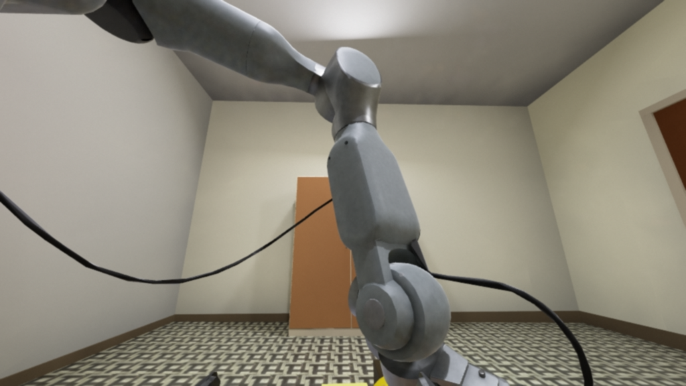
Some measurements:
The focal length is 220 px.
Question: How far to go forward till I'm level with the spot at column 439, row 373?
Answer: 92 mm

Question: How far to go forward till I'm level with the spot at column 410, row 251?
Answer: 149 mm

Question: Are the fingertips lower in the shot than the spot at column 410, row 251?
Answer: yes

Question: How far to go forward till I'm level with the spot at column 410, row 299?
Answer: 85 mm

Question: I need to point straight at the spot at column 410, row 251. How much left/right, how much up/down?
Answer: 96 mm to the right and 22 mm up

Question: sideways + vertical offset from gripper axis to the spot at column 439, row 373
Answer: 106 mm to the right and 81 mm down

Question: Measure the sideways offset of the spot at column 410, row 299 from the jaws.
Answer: 76 mm to the right

